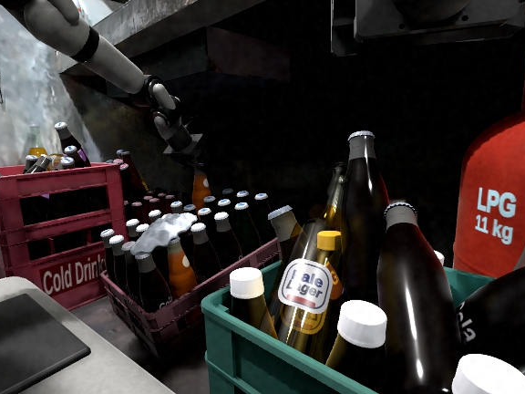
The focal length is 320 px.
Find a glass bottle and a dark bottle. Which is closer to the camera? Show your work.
Glass bottle: pixel (308, 320), depth ≈ 25.3 cm
Dark bottle: pixel (225, 249), depth ≈ 68.0 cm
Compare the depths: 25.3 < 68.0
Closer: glass bottle
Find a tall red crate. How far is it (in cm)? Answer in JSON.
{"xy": [75, 286], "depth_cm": 80.3}
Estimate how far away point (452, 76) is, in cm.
82.6
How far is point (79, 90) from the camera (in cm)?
115.8
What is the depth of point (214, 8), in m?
0.63
